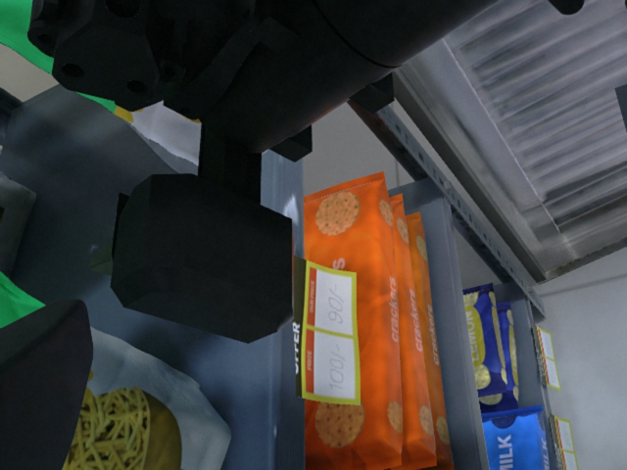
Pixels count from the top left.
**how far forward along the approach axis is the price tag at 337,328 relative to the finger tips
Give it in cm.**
34 centimetres

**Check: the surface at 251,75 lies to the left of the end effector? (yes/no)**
yes

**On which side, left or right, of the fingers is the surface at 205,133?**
left

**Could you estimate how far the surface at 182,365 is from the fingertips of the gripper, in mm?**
402 millimetres

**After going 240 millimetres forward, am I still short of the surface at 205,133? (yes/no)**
no

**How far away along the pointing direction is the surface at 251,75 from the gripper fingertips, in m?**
0.14 metres

